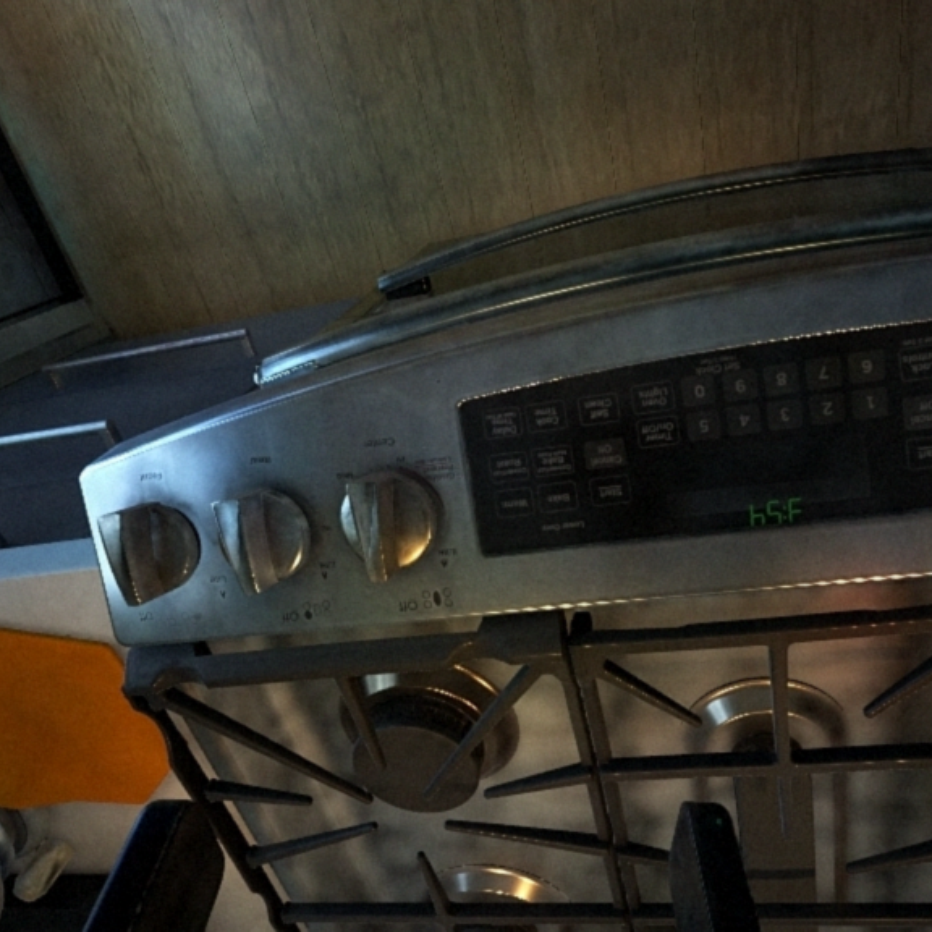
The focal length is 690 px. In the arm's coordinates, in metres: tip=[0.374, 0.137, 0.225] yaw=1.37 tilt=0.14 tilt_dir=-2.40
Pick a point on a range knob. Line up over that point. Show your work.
Range knob: pixel (139, 568)
Going straight down, the gripper lands at: (552, 332)
Gap right in the image ≈ -0.215 m
Gap up in the image ≈ -0.119 m
Image right, in the arm's axes = (cos(yaw), sin(yaw)) = (cos(1.37), sin(1.37)) = (0.199, 0.980)
Image up, in the arm's axes = (-sin(yaw), cos(yaw)) = (-0.980, 0.199)
Move = gap right × image right + gap up × image up = -0.215 × (0.199, 0.980) + (-0.119) × (-0.980, 0.199) = (0.074, -0.234) m
New position = tip + move = (0.374, 0.137) + (0.074, -0.234) = (0.448, -0.097) m
Distance to move = √(0.074² + (-0.234)²) = 0.245 m
Lined up already (within 0.02 m)? 0.245 ≥ 0.02, so no
